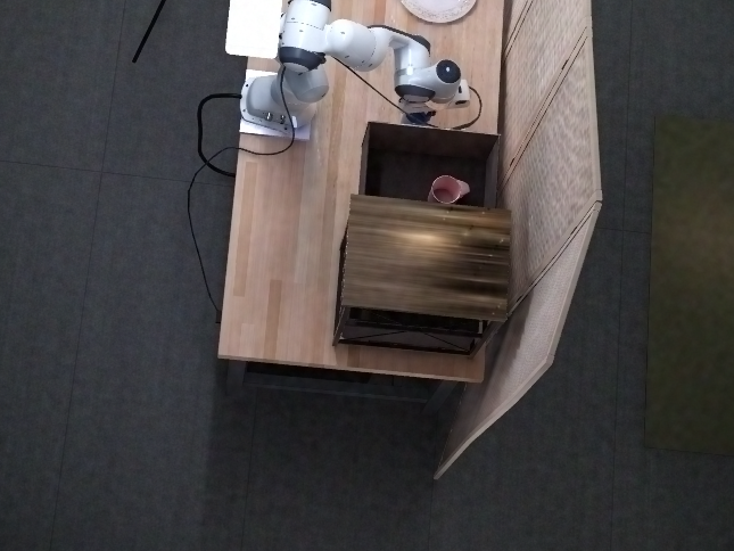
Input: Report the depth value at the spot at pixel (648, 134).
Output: 19.4 ft
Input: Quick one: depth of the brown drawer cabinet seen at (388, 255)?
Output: 14.3 ft
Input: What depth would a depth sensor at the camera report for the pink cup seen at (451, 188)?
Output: 15.2 ft
